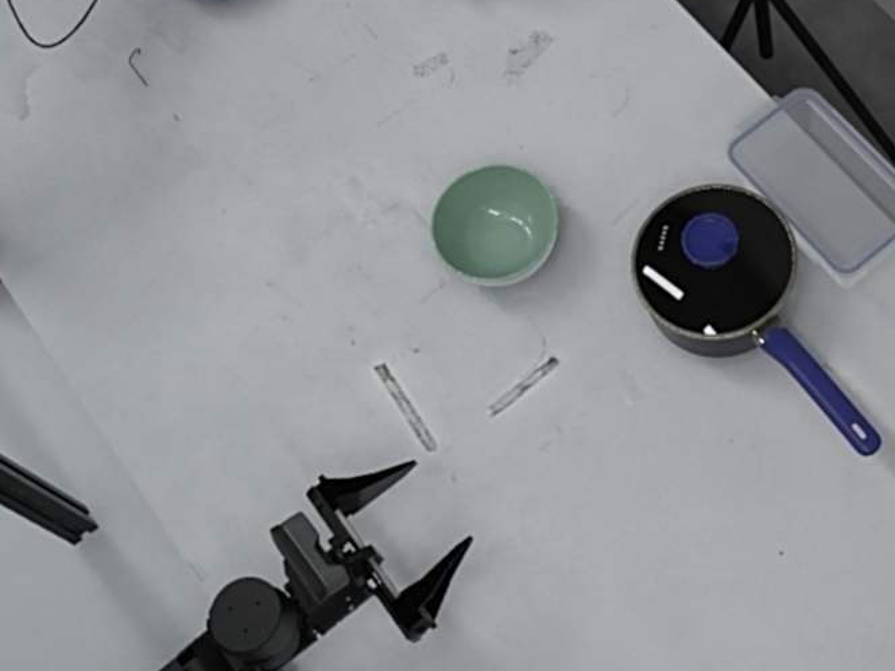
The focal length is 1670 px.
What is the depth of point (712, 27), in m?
2.71
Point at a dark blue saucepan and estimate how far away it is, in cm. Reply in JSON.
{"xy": [802, 361], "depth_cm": 156.0}
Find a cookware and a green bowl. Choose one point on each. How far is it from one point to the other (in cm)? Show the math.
Cookware: pixel (747, 267), depth ≈ 160.5 cm
Green bowl: pixel (504, 216), depth ≈ 174.8 cm
Gap in the image plane ≈ 25.2 cm
Depth gap = 174.8 − 160.5 = 14.3 cm
Distance = √(gap in the image plane² + depth gap²) = √(25.2² + 14.3²) = 29.0 cm
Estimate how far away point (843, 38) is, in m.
2.67
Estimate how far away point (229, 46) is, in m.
1.89
